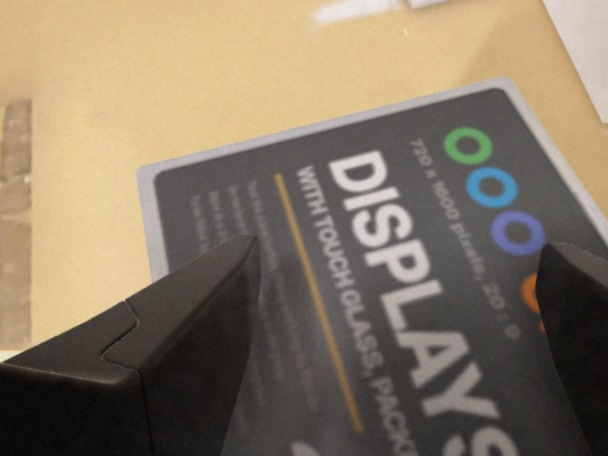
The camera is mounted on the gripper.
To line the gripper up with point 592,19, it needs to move 0.175 meters to the right.
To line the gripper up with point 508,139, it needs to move 0.029 meters to the right.
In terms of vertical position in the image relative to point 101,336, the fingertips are further up.
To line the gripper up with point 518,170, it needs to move 0.030 meters to the right.
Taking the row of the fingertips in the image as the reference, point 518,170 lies above it.
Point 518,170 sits 0.139 meters from the camera.
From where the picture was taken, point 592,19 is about 0.452 meters away.
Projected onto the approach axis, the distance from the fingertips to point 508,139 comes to 0.045 meters.
